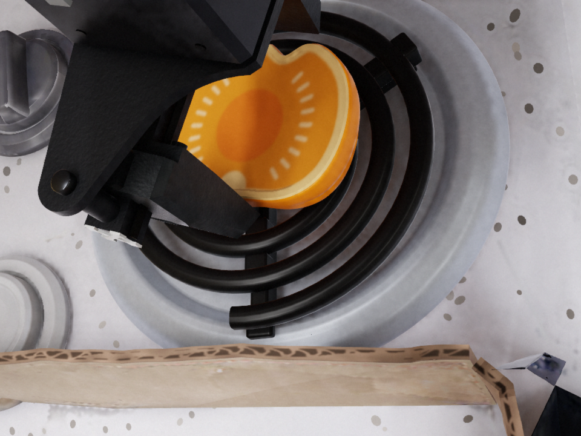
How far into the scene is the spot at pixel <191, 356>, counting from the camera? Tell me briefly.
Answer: Looks like 23.0 cm.
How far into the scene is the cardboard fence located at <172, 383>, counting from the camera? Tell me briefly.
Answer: Looks like 24.9 cm.
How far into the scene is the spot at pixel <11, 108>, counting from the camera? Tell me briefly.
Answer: Looks like 31.9 cm.
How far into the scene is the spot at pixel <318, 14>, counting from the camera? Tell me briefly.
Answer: Looks like 25.4 cm.
